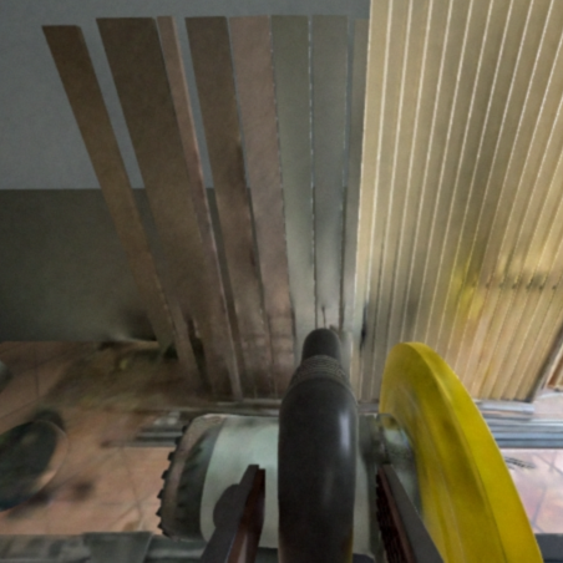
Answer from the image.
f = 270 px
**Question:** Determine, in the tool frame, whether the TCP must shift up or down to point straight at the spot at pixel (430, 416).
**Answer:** down

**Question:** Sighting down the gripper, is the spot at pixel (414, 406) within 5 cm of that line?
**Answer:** no

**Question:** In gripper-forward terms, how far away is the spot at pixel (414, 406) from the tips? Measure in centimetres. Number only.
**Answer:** 13.6

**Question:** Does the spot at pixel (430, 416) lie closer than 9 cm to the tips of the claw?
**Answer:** no

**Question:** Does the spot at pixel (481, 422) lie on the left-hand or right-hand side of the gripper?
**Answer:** right

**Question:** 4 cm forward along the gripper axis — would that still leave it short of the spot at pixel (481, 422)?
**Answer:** yes

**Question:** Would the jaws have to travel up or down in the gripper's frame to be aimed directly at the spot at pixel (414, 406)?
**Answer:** down

